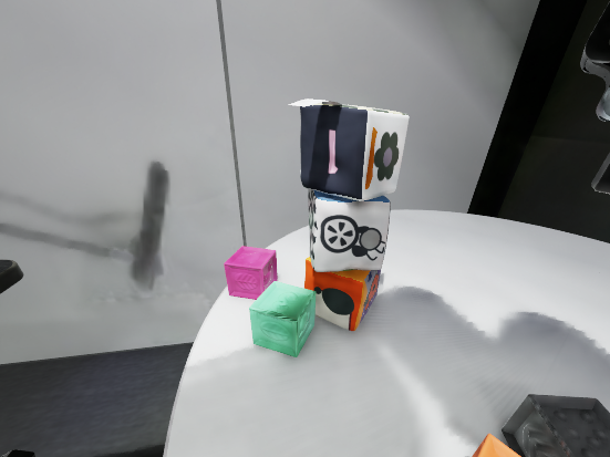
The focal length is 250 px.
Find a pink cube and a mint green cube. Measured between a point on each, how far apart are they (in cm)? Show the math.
Pink cube: pixel (256, 270), depth ≈ 33.3 cm
Mint green cube: pixel (277, 319), depth ≈ 26.1 cm
Difference in the image plane ≈ 6.4 cm
Depth difference = 33.3 - 26.1 = 7.2 cm
Distance = sqrt(difference in the image plane^2 + depth difference^2) = sqrt(6.4^2 + 7.2^2) = 9.6 cm
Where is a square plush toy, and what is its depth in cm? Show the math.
Location: (342, 245)
Opposite edges: (310, 230), (388, 230)
Size in the image = 388 - 310 = 78 px
True size ≈ 8.1 cm
Depth = focal length * true size / size in the image = 250 * 8.1 / 78 = 26.0 cm
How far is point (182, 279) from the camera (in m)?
1.018
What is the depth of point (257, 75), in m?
0.752
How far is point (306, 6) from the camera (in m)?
0.701
